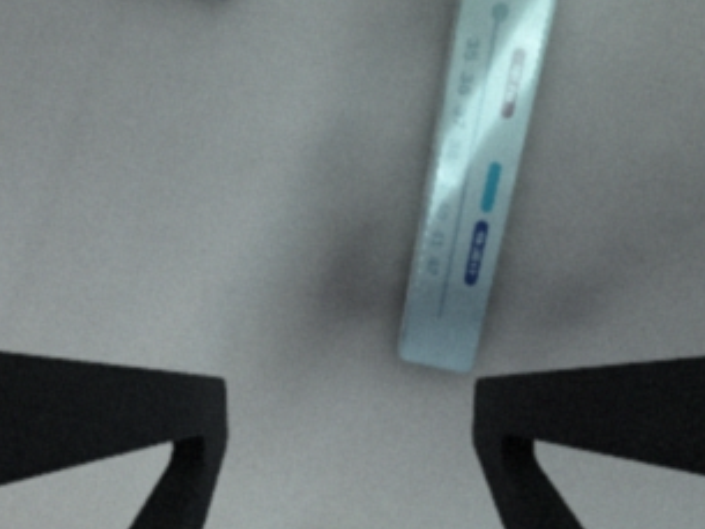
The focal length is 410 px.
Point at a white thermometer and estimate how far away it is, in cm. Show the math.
Position in the image: (461, 248)
Endpoints: (431, 152), (517, 171)
Span in pixels = √((517 - 431)² + (171 - 152)²) = 88 px
True span ≈ 3.0 cm
Depth = focal length × true span / span in pixels = 410 × 3.0 / 88 = 14.0 cm
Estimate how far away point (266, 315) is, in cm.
17.7
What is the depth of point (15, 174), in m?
0.175
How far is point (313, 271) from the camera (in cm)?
16.9
